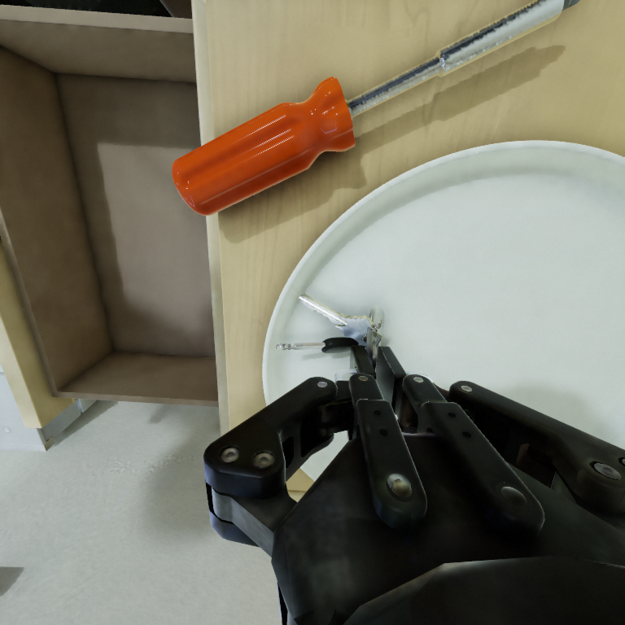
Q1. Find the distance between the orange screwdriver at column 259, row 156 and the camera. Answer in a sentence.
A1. In this image, the depth of the orange screwdriver at column 259, row 156 is roughly 12.4cm.

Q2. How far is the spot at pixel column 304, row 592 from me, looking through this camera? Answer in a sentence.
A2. The spot at pixel column 304, row 592 lies at roughly 5.2cm from the camera.

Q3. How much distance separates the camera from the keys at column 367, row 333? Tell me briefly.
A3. The depth of the keys at column 367, row 333 is 15.5cm.

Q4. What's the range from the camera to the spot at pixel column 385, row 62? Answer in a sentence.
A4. The z-distance from the camera to the spot at pixel column 385, row 62 is 13.5cm.

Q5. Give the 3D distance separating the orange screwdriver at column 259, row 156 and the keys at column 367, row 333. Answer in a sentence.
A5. Taking depth into account, the orange screwdriver at column 259, row 156 and the keys at column 367, row 333 are 10.1cm apart.

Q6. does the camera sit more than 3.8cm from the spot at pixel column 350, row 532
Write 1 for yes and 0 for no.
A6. 1

